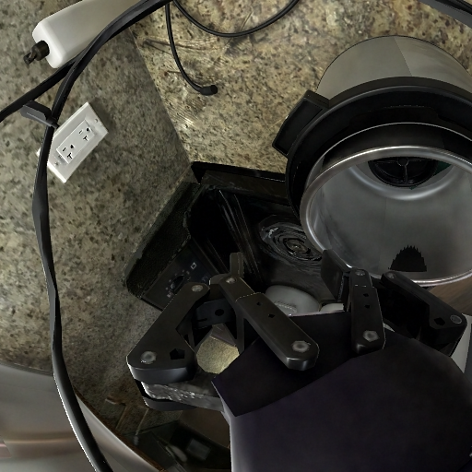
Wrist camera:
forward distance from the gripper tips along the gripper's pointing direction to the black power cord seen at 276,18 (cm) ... 13.7
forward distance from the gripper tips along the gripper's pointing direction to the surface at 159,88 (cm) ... 32.7
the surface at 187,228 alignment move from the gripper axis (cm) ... 12.3 to the left and 6.6 down
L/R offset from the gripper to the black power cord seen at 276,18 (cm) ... 2.1 to the right
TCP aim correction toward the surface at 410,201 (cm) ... 21.5 to the right and 3.0 up
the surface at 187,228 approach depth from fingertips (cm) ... 31.1
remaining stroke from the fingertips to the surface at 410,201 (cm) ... 11.7
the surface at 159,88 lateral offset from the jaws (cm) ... 17.7 to the left
